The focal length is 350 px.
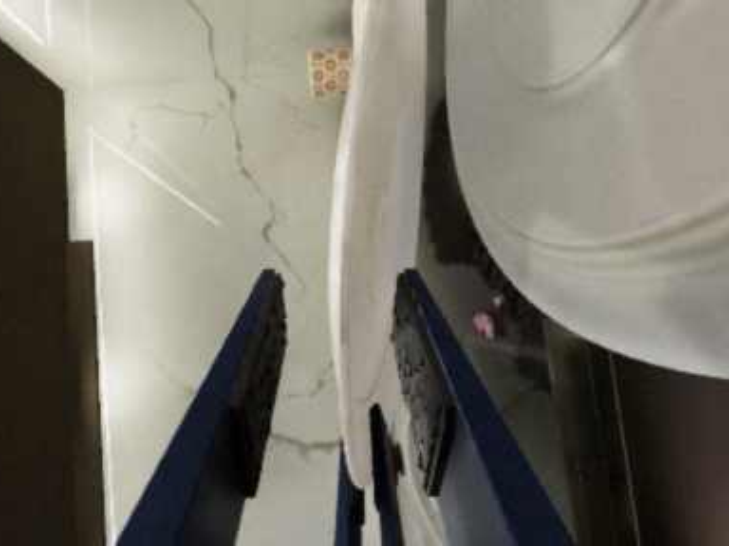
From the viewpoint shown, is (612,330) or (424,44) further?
(424,44)

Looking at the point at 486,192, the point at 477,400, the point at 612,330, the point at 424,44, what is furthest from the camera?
the point at 424,44

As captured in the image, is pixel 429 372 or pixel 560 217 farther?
pixel 560 217

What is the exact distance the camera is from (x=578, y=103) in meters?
0.132

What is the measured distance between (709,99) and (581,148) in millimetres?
41

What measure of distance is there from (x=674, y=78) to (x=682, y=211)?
1.37 inches

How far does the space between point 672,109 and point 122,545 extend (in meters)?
0.146

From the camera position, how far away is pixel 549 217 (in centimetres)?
15.4

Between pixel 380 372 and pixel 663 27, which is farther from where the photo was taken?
pixel 380 372

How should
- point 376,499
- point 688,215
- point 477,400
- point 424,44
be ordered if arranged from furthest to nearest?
point 424,44 → point 376,499 → point 688,215 → point 477,400

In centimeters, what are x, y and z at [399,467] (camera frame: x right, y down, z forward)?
(4.1, 24.3, 44.6)

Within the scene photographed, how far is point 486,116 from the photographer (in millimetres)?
195

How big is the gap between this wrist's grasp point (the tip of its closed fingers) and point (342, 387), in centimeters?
2.4

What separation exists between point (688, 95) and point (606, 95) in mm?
27

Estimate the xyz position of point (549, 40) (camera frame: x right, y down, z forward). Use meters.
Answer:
(0.071, -0.090, 0.143)

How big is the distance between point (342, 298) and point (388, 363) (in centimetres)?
21.5

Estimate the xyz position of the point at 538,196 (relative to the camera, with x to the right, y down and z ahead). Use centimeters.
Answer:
(7.4, -3.3, 16.0)

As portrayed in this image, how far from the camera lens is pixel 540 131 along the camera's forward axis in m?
0.154

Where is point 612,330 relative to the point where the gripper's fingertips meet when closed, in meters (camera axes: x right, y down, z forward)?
(0.103, 0.011, 0.036)

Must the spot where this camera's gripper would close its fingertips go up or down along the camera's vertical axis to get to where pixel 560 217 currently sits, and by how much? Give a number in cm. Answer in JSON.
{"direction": "up", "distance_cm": 3.3}

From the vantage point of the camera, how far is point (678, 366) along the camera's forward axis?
123 mm

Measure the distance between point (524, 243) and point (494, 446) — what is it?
139 millimetres

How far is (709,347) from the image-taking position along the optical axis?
0.366ft

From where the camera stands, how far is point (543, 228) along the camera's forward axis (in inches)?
6.23

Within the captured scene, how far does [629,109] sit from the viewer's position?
11.3 cm

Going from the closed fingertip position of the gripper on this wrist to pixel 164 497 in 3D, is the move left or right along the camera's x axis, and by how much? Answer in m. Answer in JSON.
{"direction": "left", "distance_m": 0.017}

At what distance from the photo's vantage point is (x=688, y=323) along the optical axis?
11.4 centimetres
